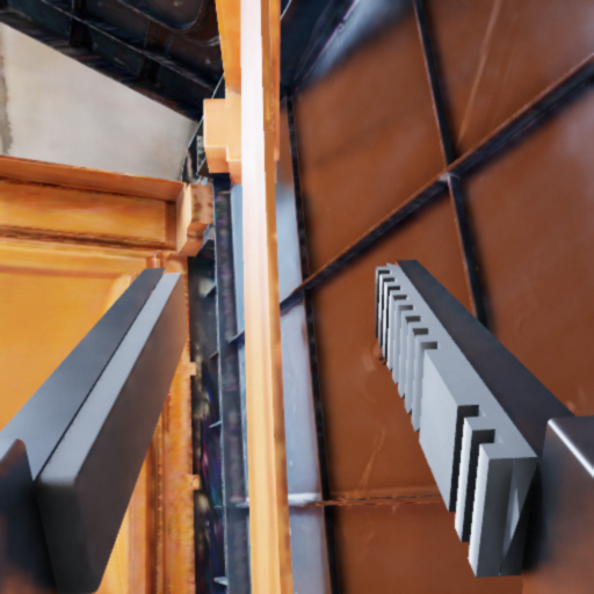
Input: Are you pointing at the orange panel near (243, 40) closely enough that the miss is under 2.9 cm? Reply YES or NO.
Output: NO
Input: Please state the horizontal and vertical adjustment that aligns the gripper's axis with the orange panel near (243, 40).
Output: left by 1.0 cm, then up by 4.7 cm
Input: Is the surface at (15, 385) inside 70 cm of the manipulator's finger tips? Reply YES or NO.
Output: YES
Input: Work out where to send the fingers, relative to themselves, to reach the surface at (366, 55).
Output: right by 4.4 cm, then up by 5.1 cm, then forward by 20.6 cm
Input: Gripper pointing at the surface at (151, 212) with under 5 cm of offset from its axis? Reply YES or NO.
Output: NO
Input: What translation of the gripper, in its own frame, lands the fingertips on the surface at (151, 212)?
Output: left by 10.3 cm, then down by 5.9 cm, then forward by 37.4 cm
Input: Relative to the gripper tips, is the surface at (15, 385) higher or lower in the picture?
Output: lower
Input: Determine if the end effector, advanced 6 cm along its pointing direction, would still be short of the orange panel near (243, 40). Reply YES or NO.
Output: YES
